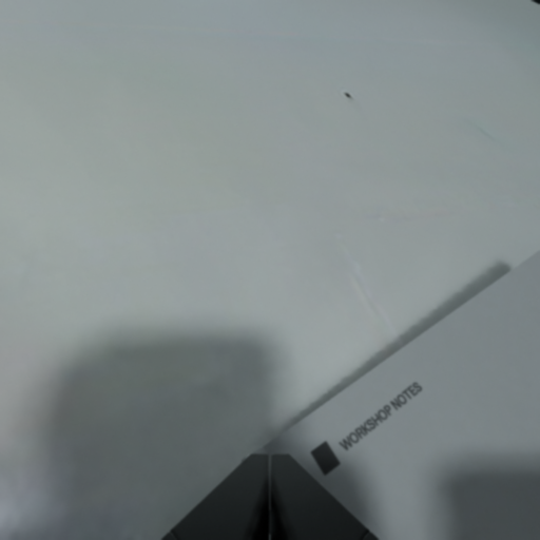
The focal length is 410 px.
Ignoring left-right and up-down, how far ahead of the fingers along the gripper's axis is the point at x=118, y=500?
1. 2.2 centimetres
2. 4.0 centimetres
1
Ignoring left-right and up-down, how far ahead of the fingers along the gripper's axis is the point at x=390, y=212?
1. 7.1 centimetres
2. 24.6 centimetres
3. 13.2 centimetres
3
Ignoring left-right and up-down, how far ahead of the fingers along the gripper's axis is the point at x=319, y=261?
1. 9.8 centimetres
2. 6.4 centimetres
1
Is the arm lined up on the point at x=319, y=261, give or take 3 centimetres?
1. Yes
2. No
2
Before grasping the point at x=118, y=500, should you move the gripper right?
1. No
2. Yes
1
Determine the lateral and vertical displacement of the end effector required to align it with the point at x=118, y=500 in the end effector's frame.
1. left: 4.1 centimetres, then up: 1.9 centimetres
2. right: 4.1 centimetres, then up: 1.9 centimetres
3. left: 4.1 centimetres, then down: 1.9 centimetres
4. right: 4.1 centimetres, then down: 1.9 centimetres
3
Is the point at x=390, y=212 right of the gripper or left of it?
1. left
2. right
2
